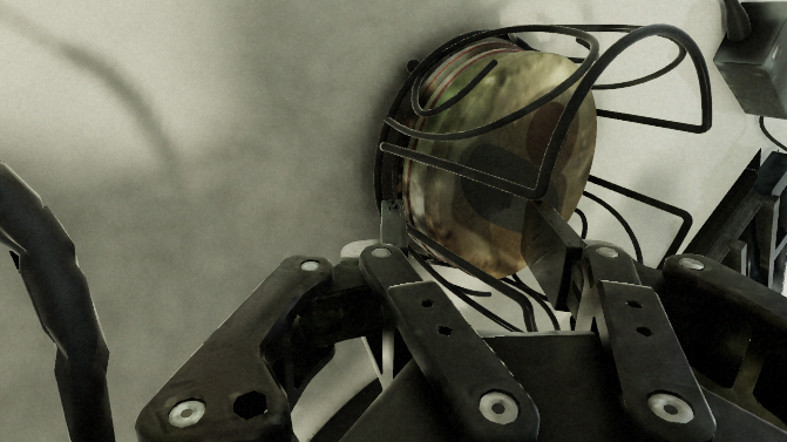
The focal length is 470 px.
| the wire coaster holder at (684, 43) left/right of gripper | Right |
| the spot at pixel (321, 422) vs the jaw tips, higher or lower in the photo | Lower |
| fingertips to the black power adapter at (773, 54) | 0.314 m |
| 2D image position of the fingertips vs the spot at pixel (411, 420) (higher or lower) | Higher |
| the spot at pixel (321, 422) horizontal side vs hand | Left |
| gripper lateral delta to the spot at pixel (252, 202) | Left 0.077 m |
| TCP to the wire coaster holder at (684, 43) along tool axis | 0.009 m |
